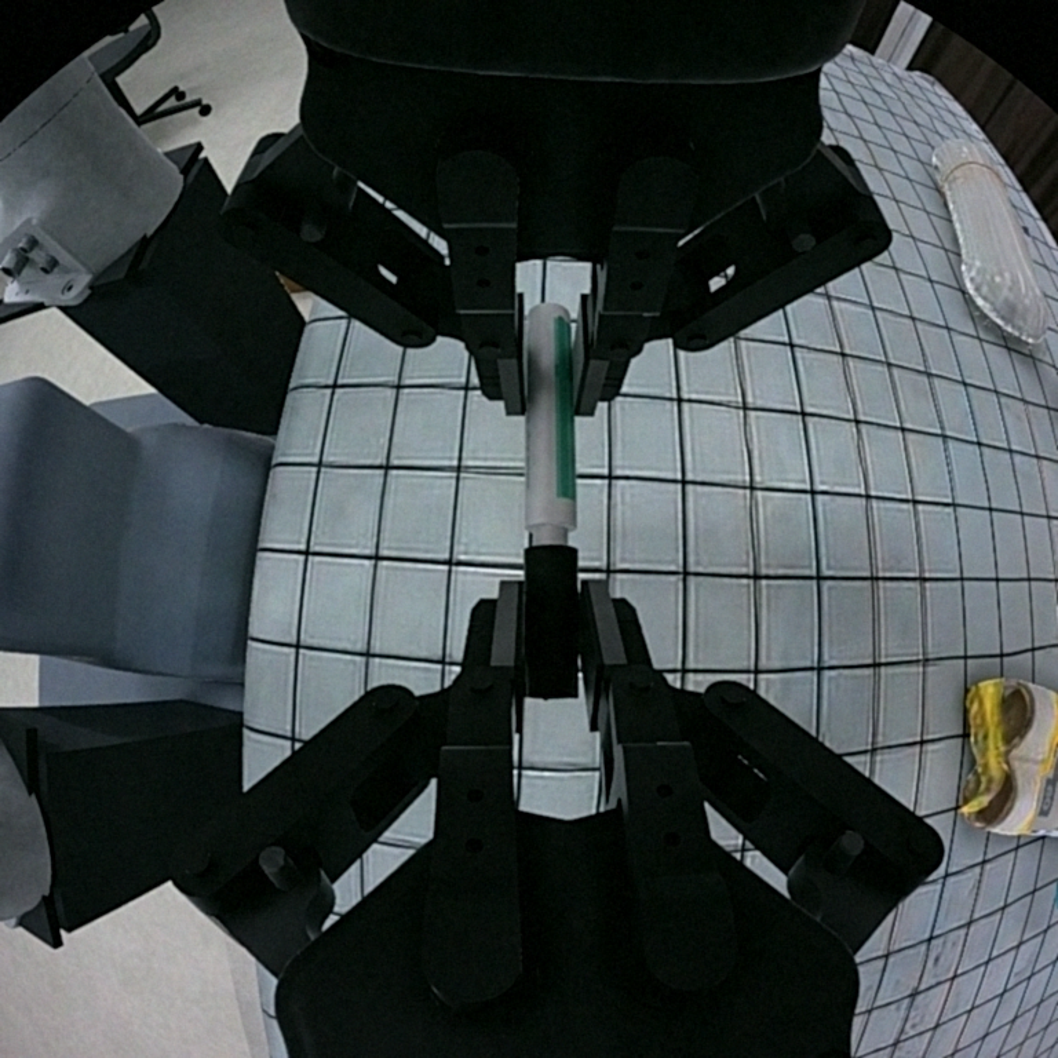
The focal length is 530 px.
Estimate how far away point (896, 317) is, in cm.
28.6
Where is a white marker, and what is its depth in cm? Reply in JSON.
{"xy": [557, 458], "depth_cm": 15.0}
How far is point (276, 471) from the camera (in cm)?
26.1
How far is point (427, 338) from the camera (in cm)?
11.8
